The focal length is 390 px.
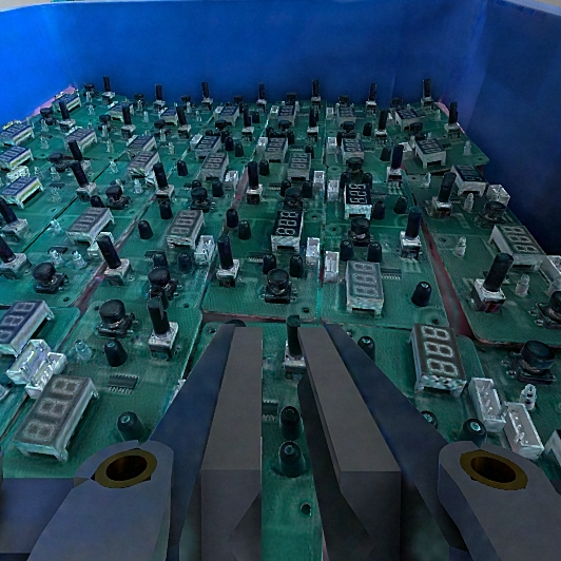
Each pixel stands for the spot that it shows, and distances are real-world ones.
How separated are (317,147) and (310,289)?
155 millimetres

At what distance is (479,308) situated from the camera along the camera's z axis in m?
0.17

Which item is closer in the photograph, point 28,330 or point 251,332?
point 251,332

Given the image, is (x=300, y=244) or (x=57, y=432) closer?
(x=57, y=432)

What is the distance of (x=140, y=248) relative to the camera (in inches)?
7.99

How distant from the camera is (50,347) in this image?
0.505 feet

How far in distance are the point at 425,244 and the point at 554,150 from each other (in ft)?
0.27

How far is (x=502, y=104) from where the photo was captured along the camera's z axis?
25.3 cm

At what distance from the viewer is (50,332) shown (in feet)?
0.53

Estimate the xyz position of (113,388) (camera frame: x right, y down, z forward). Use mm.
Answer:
(-60, 37, 140)

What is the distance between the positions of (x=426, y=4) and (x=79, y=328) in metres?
0.36

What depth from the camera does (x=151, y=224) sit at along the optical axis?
0.716 ft

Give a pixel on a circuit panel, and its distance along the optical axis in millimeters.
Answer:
(407, 128), 310 millimeters

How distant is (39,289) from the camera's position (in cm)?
17.9

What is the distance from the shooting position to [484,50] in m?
0.28

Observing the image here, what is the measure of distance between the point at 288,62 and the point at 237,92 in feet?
0.19

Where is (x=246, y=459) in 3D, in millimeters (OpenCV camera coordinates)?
(-5, 23, 53)

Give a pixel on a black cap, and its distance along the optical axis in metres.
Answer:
(294, 421), 0.122 metres

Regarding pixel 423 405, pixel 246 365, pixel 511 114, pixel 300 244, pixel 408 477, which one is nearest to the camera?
pixel 408 477
